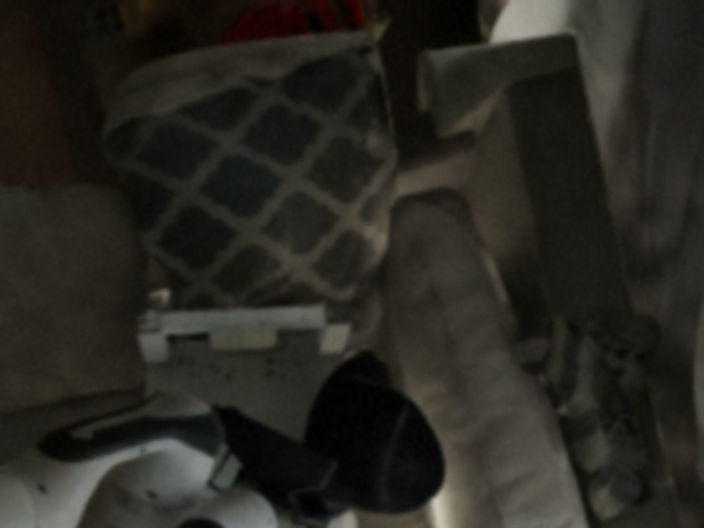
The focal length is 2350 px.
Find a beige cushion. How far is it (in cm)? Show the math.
Position in the image: (18, 302)
Edges: (28, 186), (68, 396)
Size in the image = √((68 − 28)² + (396 − 186)²) = 214 px
True size ≈ 31.0 cm
Distance = focal length × true size / size in the image = 2350 × 31.0 / 214 = 340.4 cm
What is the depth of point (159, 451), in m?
2.538
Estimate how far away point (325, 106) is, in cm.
317.0
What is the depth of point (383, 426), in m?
2.782
